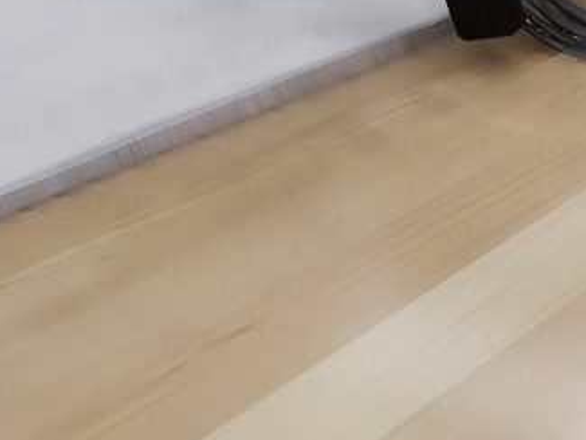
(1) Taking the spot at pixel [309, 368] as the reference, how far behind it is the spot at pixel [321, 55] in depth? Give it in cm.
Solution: 10.7
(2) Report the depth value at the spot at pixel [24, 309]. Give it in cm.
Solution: 31.2
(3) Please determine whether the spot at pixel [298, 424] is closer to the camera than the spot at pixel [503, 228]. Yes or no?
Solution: Yes.
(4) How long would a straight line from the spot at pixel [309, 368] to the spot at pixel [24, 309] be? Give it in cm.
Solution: 7.1
